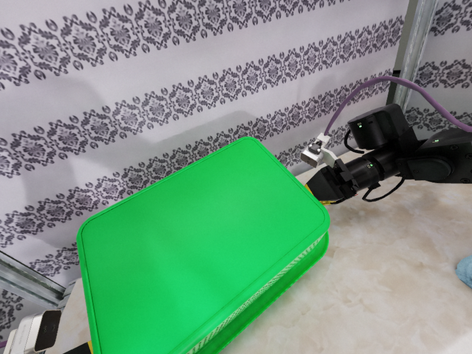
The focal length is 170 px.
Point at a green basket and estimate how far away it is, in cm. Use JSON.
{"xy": [138, 272], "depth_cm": 19.9}
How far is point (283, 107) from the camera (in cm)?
48.0
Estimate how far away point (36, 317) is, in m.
0.216
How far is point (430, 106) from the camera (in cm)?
53.4
